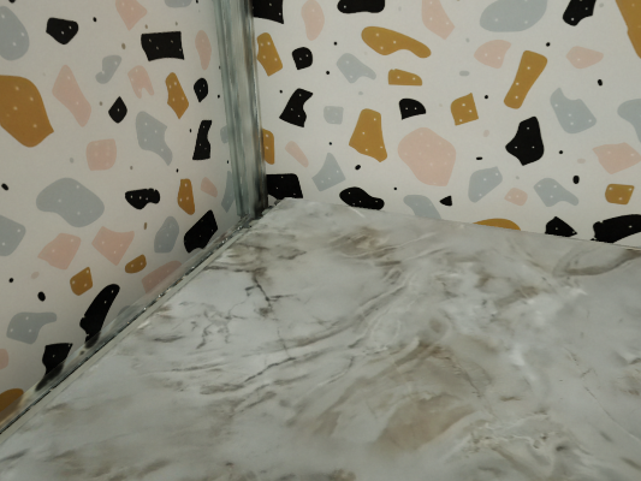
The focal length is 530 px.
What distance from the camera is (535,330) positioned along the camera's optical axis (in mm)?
373

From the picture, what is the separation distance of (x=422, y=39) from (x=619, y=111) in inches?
7.06

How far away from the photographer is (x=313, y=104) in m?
0.556

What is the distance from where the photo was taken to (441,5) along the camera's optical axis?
1.543ft

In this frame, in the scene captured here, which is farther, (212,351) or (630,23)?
(630,23)

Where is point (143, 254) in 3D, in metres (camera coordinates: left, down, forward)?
(0.164, 0.013, 0.489)

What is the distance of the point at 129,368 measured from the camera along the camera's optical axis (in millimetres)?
348

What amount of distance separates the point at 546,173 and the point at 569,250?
0.259 feet

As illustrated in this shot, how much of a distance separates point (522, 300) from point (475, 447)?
0.501 feet

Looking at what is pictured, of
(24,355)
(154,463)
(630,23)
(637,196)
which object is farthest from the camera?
(637,196)

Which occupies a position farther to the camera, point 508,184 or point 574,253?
point 508,184

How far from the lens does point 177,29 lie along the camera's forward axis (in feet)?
1.586

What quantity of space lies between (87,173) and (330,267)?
0.693ft

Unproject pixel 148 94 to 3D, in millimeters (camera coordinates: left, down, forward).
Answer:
(152, -129, 464)

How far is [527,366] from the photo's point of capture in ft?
1.119

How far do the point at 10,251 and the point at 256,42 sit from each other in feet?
1.045

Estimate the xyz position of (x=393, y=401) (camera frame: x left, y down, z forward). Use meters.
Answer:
(-0.043, 0.095, 0.317)

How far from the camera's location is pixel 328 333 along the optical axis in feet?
1.230

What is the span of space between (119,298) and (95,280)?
3.6 cm

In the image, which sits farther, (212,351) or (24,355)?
(24,355)

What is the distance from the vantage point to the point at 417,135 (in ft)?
1.741

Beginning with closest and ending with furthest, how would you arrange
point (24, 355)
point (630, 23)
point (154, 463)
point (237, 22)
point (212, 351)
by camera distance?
point (154, 463)
point (212, 351)
point (24, 355)
point (630, 23)
point (237, 22)

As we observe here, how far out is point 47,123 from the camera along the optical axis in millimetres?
376
